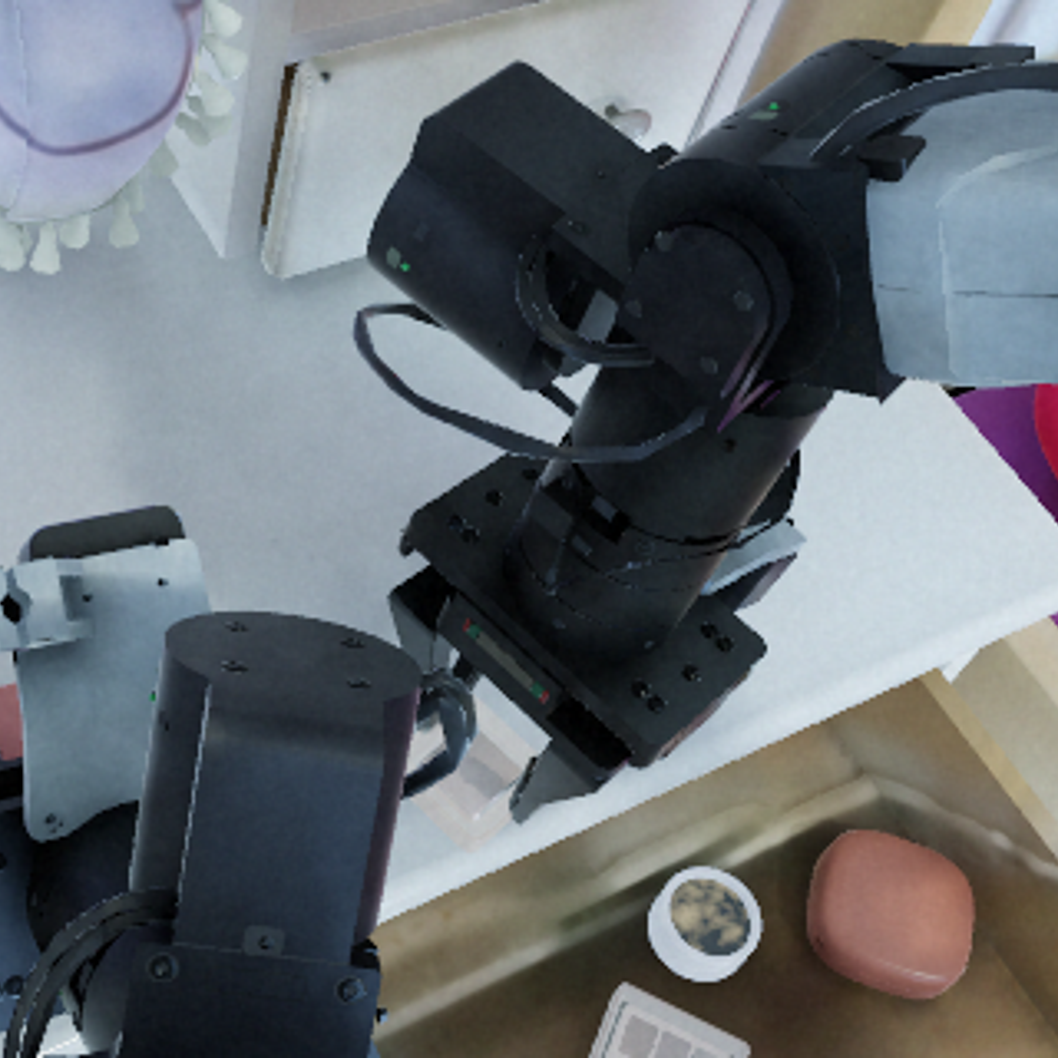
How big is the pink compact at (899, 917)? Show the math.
Real size ≈ 7.1 cm
Edges: (810, 887), (971, 941)
Size in pixels = √((971 - 810)² + (941 - 887)²) = 170 px
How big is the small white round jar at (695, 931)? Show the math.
Real size ≈ 4.9 cm
Edges: (664, 963), (743, 884)
Size in pixels = √((743 - 664)² + (963 - 884)²) = 112 px
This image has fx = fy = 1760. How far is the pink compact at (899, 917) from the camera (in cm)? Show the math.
Depth = focal length · real size / size in pixels = 1760 · 7.1 / 170 = 73.5 cm
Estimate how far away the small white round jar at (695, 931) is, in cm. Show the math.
Depth = focal length · real size / size in pixels = 1760 · 4.9 / 112 = 77.0 cm
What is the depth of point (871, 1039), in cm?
76.2
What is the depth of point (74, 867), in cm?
44.4
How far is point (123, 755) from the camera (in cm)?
45.2
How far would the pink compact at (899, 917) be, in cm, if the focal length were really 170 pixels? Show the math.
Depth = focal length · real size / size in pixels = 170 · 7.1 / 170 = 7.1 cm
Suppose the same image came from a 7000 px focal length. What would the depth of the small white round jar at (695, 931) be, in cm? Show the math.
Depth = focal length · real size / size in pixels = 7000 · 4.9 / 112 = 306.2 cm
